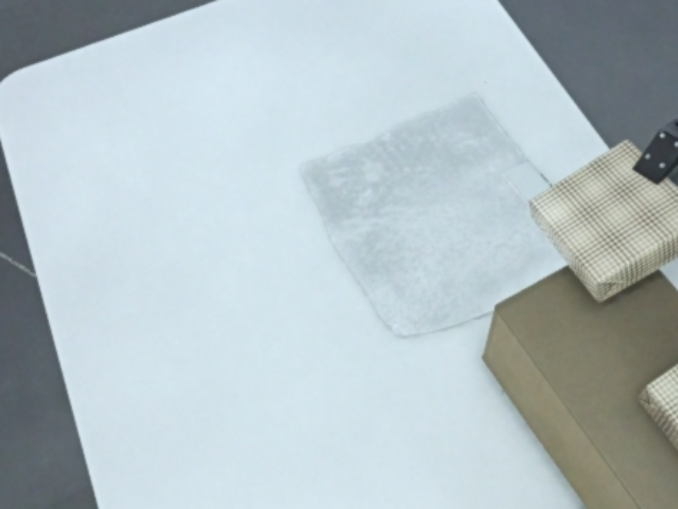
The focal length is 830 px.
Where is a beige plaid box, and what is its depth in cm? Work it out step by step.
Location: (597, 205)
Edges: (561, 256), (675, 184)
Apparent size = √((675 - 561)² + (256 - 184)²) = 135 px
Physical size ≈ 10.5 cm
Depth = focal length × physical size / apparent size = 830 × 10.5 / 135 = 64.6 cm
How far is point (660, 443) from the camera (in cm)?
61.8
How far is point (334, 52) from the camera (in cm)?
98.4
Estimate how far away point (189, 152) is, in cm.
91.3
